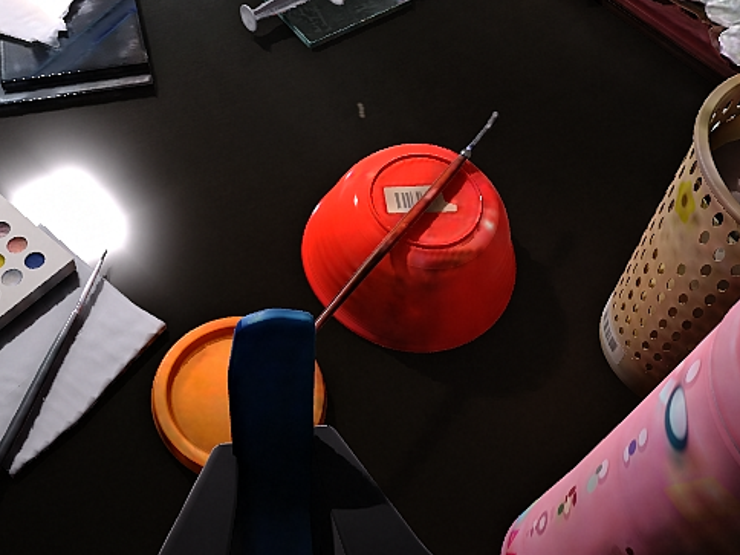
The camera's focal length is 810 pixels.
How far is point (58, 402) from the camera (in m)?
0.374
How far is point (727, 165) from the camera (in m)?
0.326
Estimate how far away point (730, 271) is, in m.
0.294
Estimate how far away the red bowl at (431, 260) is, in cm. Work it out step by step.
Real span ≈ 8.8 cm
Edges: (388, 348), (505, 212)
Apparent span = √((505 - 388)² + (348 - 212)²) = 179 px
Distance = focal length · real span / apparent span = 810 · 8.8 / 179 = 39.8 cm
